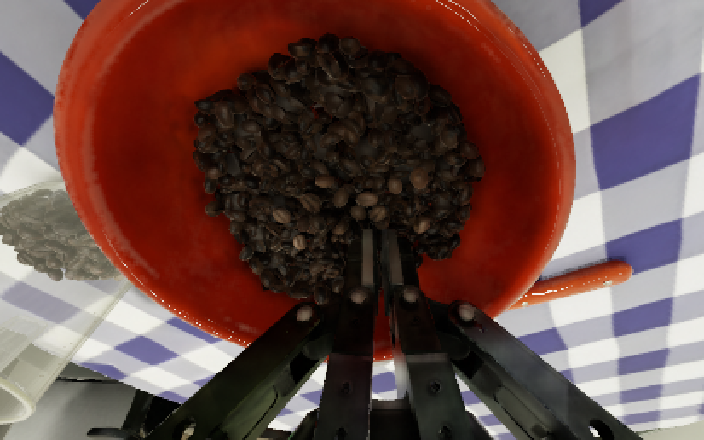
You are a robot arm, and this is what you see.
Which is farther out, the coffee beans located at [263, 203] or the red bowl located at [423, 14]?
The coffee beans sits farther back.
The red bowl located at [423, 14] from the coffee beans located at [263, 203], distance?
~9.6cm
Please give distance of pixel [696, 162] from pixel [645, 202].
About 2.6cm apart.
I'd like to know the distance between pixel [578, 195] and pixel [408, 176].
Around 10.3cm.
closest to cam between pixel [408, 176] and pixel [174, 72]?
Pixel [174, 72] is closer.
